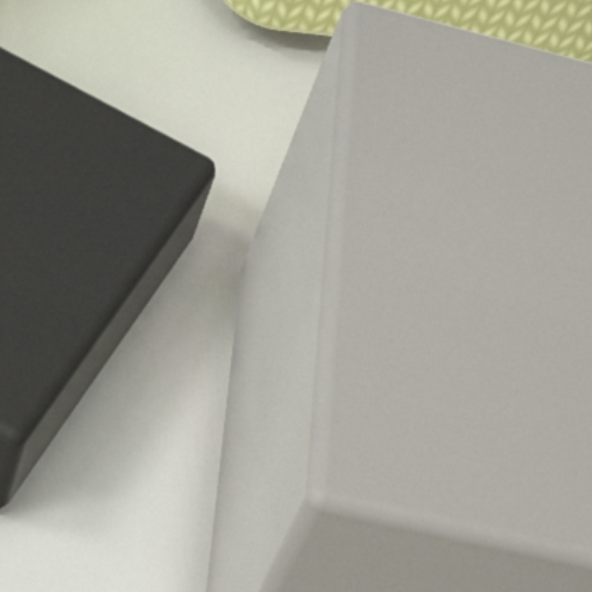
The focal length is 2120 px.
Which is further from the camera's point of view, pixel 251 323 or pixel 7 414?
pixel 251 323

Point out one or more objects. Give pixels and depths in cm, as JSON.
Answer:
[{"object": "grey case", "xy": [449, 219], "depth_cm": 50.1}]

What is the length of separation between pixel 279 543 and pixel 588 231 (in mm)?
115

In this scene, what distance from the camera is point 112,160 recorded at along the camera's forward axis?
1.928 ft

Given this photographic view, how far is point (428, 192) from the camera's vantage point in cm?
50.5

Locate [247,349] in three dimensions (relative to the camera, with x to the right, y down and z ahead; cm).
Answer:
(-1.3, 1.4, 57.0)

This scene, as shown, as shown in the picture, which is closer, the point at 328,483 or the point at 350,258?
the point at 328,483

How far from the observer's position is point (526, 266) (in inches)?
19.60

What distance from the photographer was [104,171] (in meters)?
0.584

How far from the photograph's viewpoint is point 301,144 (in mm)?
558

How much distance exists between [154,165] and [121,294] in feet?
0.158

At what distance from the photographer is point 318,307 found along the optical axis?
1.566ft

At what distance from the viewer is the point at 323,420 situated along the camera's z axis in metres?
0.452

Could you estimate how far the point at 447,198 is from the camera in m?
0.505

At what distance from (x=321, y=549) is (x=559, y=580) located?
52mm

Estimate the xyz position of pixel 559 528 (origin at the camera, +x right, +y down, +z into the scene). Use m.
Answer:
(0.056, 0.050, 0.450)

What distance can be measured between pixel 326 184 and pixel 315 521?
96mm

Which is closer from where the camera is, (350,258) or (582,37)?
(350,258)
